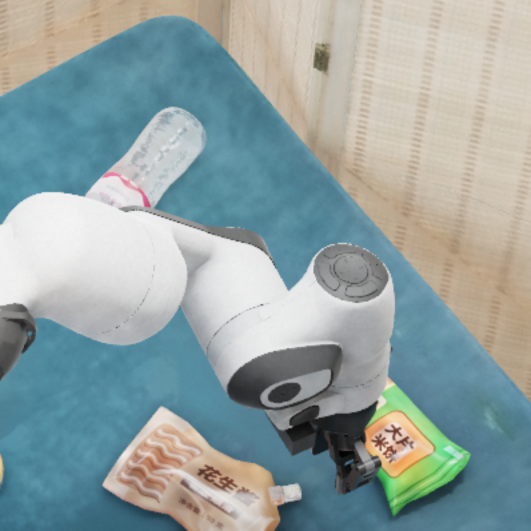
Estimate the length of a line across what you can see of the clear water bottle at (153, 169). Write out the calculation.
Actual size ~ 5.9 cm
Opposite edges: (130, 149), (170, 184)
Size in pixels = sqrt((170 - 130)**2 + (184 - 149)**2) = 53 px
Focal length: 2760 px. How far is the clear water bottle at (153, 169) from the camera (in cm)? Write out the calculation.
Depth = focal length * actual size / size in pixels = 2760 * 5.9 / 53 = 307.2 cm
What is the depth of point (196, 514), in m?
2.830
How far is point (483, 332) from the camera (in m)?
3.375
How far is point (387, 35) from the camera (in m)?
3.012
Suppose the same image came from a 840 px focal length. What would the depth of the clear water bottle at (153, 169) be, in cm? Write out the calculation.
Depth = focal length * actual size / size in pixels = 840 * 5.9 / 53 = 93.5 cm
